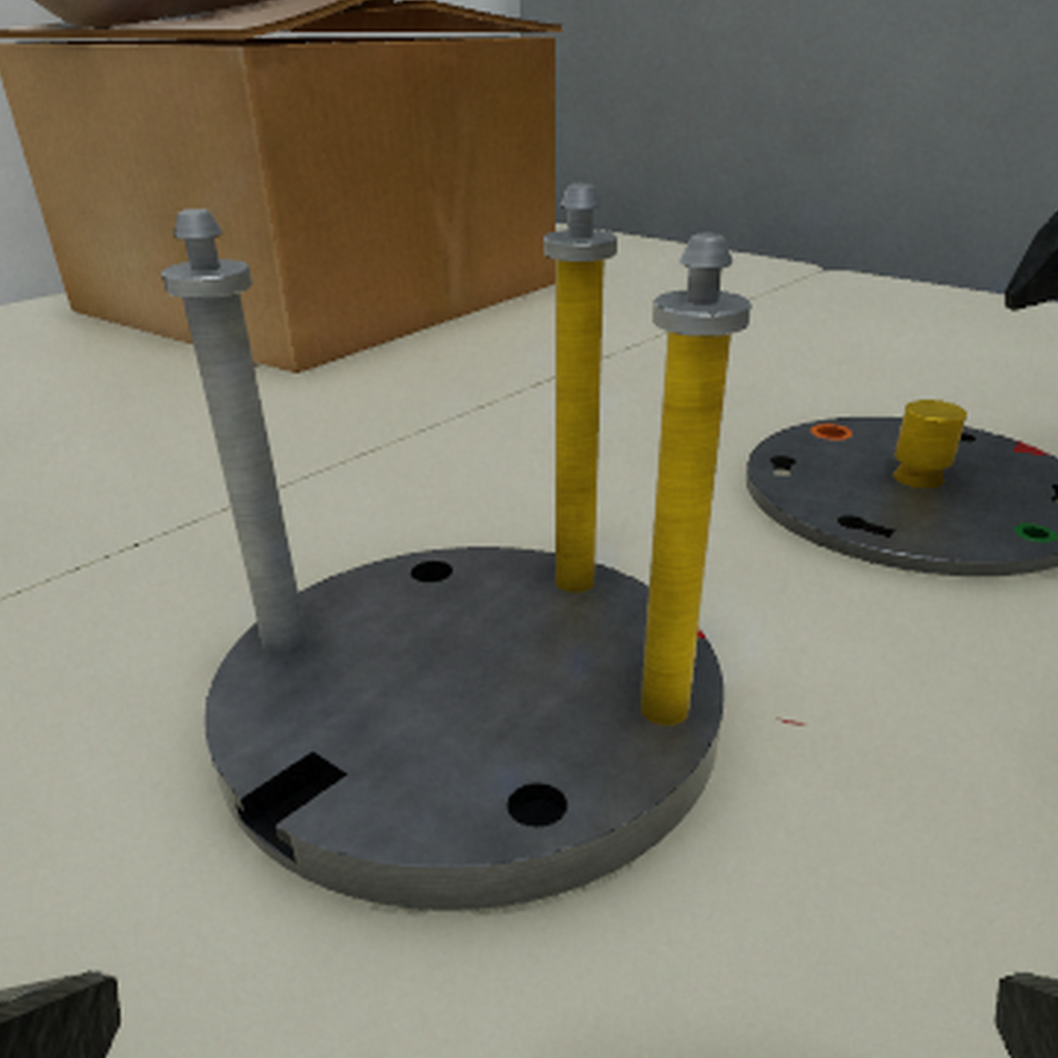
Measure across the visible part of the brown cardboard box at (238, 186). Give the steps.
Real span ≈ 32.3 cm
Endpoints: (41, 215), (554, 142)
Apparent span = sqrt((554 - 41)^2 + (215 - 142)^2) = 518 px
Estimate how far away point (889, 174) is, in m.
0.691
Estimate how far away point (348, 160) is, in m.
0.459
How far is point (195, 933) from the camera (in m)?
0.185
